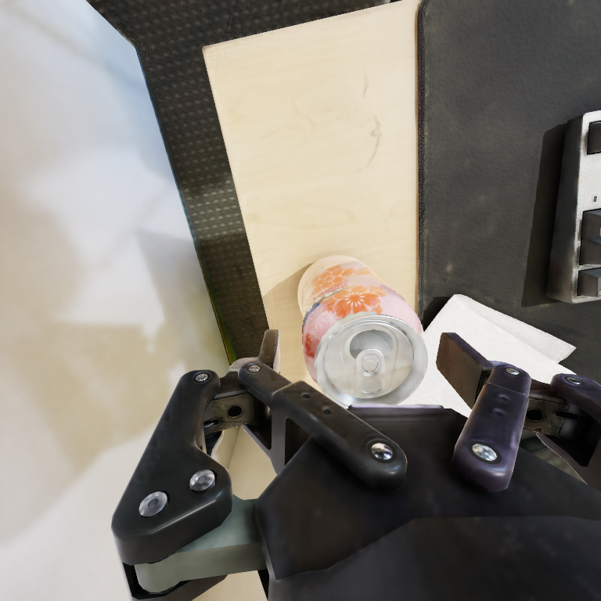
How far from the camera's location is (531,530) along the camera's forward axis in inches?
1.38

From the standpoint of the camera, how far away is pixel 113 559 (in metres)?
0.448

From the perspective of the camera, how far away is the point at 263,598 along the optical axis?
0.601 metres

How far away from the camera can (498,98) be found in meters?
0.205

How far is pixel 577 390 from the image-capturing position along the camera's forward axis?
101mm

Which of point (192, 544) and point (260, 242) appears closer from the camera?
point (192, 544)

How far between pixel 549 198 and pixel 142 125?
91.9 cm

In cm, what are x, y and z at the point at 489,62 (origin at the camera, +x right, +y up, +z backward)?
(12.8, 16.1, -19.8)

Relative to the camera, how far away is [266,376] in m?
0.107

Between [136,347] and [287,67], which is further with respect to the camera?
[136,347]

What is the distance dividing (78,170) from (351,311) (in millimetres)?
623

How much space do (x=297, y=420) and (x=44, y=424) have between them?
0.468 metres

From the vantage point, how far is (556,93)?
8.03 inches

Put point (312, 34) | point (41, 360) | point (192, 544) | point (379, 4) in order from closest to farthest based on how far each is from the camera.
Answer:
point (192, 544)
point (312, 34)
point (41, 360)
point (379, 4)

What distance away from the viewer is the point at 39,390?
1.269 ft

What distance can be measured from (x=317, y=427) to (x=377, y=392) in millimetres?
77

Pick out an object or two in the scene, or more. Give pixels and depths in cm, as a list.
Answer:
- pink can (342,297): 14.5 cm

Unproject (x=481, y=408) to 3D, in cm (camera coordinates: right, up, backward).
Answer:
(5.3, -3.1, -8.5)
